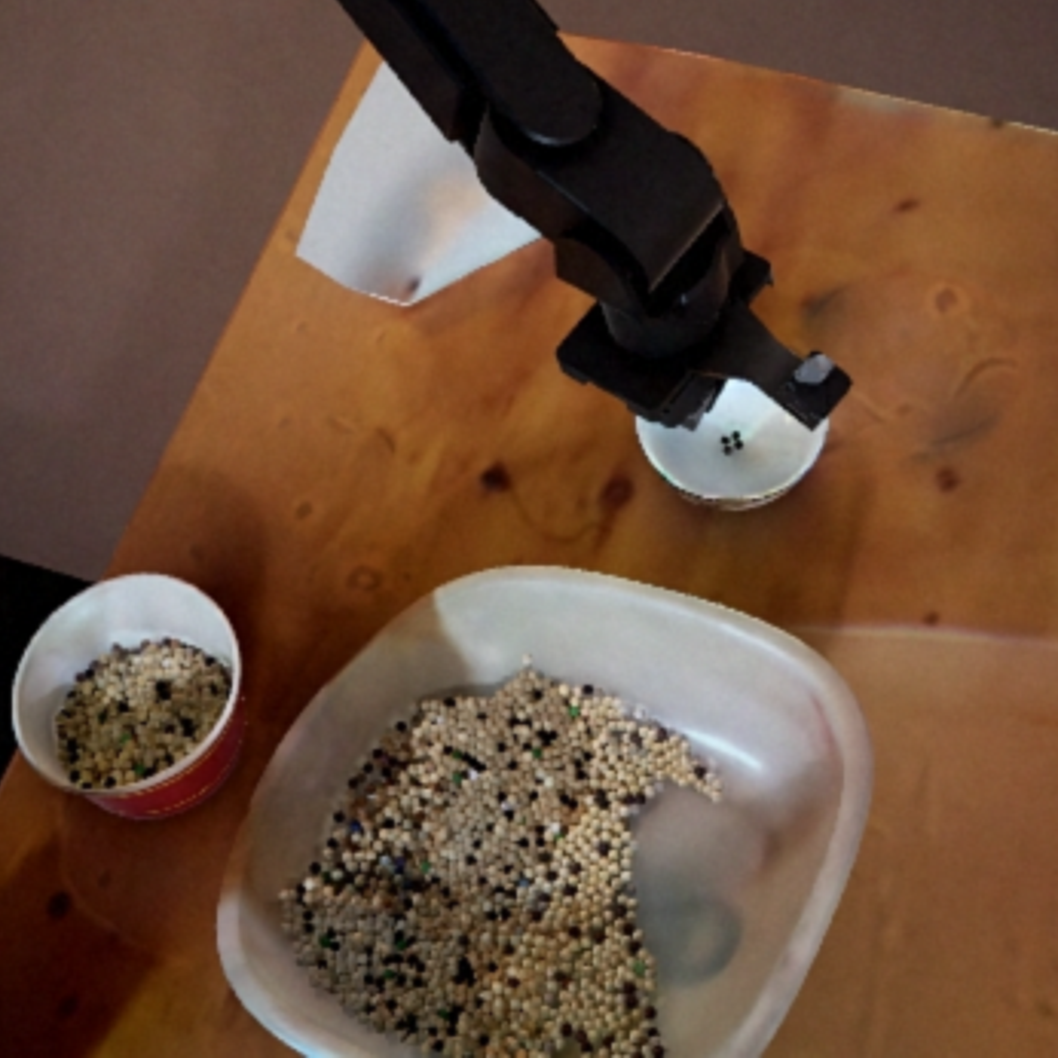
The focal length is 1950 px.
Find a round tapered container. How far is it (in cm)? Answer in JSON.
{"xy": [105, 652], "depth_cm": 106.8}
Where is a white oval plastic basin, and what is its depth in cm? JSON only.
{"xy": [649, 698], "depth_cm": 101.1}
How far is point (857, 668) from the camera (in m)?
1.076
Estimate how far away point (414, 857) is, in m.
1.005
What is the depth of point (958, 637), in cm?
108.5
